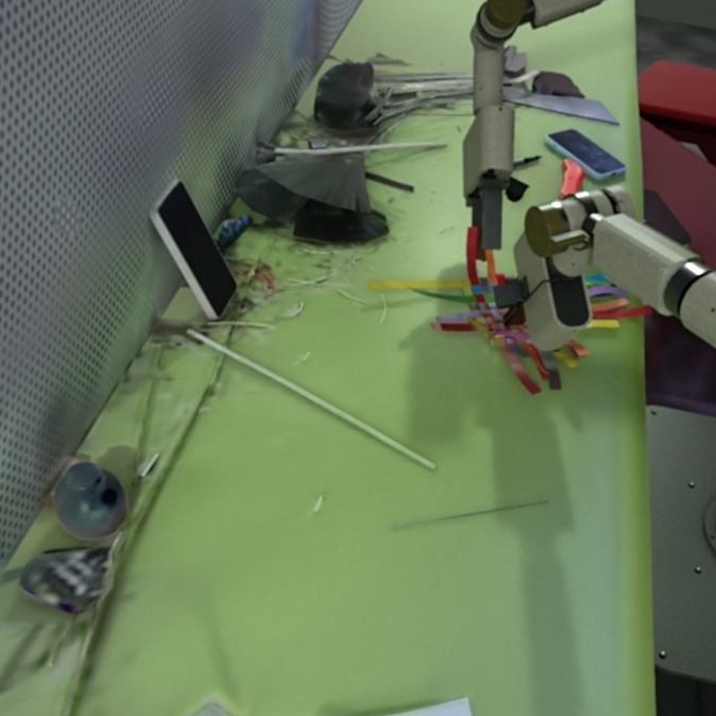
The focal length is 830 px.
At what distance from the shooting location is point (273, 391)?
0.993m

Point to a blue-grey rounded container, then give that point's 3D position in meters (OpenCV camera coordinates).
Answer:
(105, 508), at (-0.240, 0.145, 0.806)

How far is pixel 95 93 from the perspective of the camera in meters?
0.821

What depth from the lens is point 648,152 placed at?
2.134 meters

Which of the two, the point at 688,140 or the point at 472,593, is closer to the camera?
the point at 472,593

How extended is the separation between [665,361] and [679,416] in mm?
714

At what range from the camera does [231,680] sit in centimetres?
72.7

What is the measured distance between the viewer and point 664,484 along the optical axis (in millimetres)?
1455

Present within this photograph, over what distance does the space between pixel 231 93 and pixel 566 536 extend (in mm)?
757

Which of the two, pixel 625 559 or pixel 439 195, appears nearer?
pixel 625 559

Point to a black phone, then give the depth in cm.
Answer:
[170, 203], 100.8 cm

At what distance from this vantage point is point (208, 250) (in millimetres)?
1068

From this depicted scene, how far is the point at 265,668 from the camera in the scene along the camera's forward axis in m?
0.736

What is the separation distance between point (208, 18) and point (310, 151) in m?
0.300

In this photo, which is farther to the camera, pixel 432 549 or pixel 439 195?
pixel 439 195

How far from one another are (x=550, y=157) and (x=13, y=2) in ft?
3.271

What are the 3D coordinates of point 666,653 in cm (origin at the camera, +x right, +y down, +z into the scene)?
(46.9, 45.0, 120.8)

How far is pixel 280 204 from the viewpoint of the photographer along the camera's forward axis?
4.123 ft

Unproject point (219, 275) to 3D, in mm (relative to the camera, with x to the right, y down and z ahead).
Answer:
(-175, -105, 1086)

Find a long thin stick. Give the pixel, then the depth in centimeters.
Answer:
(254, 365), 101.3 centimeters

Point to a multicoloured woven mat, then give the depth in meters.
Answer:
(482,292), 1.152 meters
